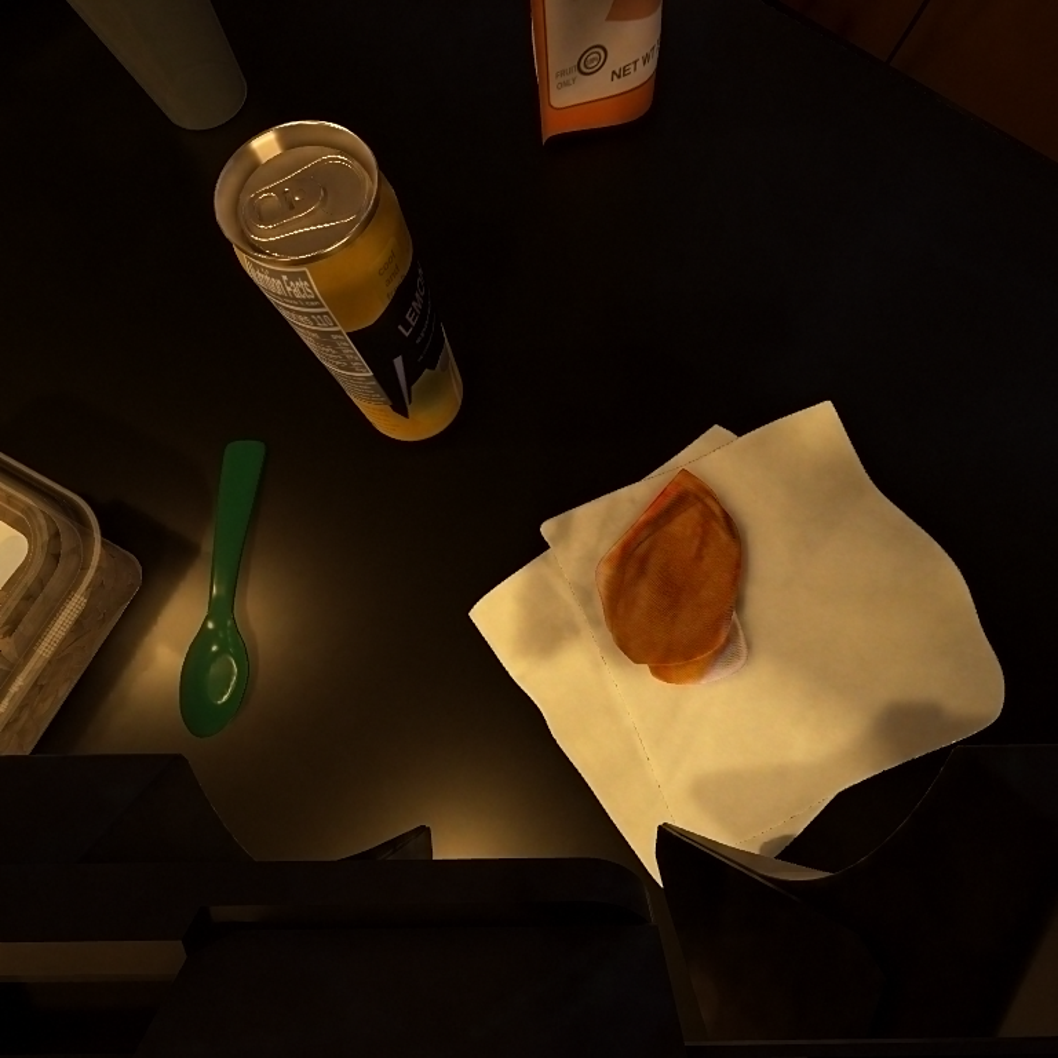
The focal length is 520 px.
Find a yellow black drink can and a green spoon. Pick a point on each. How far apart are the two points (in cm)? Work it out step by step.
Yellow black drink can: pixel (329, 226), depth ≈ 16.1 cm
Green spoon: pixel (227, 661), depth ≈ 26.8 cm
Gap in the image plane ≈ 18.6 cm
Depth gap = 26.8 − 16.1 = 10.7 cm
Distance = √(gap in the image plane² + depth gap²) = √(18.6² + 10.7²) = 21.5 cm
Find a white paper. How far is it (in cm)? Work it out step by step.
Location: (816, 586)
Opposite edges: (562, 749), (921, 528)
Apparent span = √((921 − 562)² + (749 − 528)²) = 422 px
True span ≈ 20.6 cm
Distance from the camera = focal length × true span / apparent span = 520 × 20.6 / 422 = 25.4 cm
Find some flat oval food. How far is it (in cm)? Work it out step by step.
Location: (682, 628)
Opposite edges: (663, 490), (676, 684)
Apparent span = √((676 − 663)² + (684 − 490)²) = 194 px
True span ≈ 9.6 cm
Distance from the camera = focal length × true span / apparent span = 520 × 9.6 / 194 = 25.7 cm
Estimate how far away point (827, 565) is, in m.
0.261
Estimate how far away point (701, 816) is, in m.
0.239
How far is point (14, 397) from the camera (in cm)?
31.2
